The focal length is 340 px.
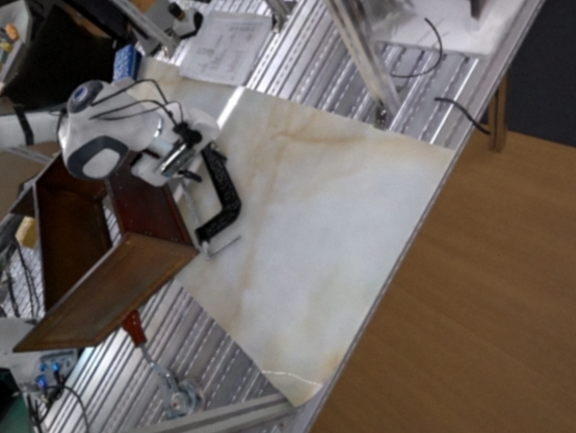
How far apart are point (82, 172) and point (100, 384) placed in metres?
0.576

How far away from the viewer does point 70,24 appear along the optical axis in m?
1.642

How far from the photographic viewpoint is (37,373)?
2.795ft

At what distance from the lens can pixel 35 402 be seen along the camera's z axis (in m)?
0.934

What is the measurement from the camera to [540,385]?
1.058 metres

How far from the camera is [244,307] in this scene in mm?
700

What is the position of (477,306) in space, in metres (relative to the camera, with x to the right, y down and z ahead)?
(0.602, 0.279, 1.164)

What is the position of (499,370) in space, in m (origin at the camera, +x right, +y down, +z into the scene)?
(0.624, 0.448, 1.107)

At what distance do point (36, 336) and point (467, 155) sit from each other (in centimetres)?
140.3

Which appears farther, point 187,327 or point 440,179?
point 187,327

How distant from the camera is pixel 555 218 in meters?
1.119

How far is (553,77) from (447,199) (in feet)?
1.795

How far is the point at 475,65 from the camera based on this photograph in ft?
1.960

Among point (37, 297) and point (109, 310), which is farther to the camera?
point (37, 297)

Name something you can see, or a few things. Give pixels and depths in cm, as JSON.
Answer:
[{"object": "red handled lever", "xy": [180, 395], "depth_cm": 68.2}]

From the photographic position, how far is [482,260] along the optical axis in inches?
46.61

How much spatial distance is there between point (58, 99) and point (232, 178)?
1.555m

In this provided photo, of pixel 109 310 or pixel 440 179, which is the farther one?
pixel 109 310
